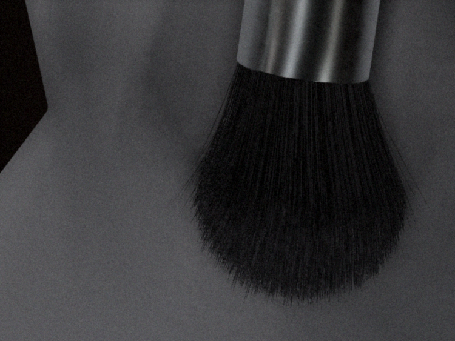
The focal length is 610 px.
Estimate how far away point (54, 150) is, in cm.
11.2
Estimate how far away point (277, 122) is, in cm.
8.4
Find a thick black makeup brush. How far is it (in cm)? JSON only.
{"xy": [321, 169], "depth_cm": 8.6}
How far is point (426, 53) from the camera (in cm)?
10.5
